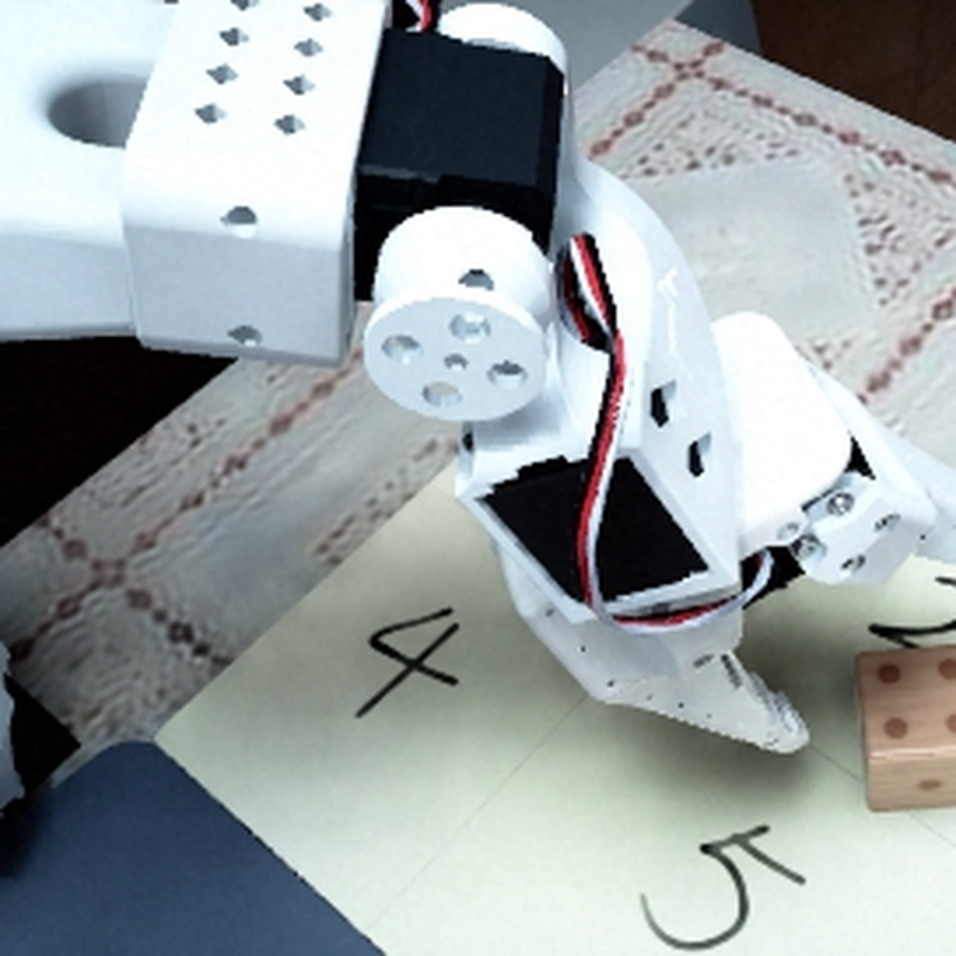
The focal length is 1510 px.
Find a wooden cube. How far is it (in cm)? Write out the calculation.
Pixel: (926, 744)
Edge pixels: (918, 648), (931, 808)
Size in pixels = sqrt((931 - 918)^2 + (808 - 648)^2) = 161 px
Physical size ≈ 3.8 cm
Distance from the camera = focal length * physical size / size in pixels = 1510 * 3.8 / 161 = 35.6 cm
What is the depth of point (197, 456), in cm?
46.2
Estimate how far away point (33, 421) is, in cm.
130.3
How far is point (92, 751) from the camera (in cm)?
40.2
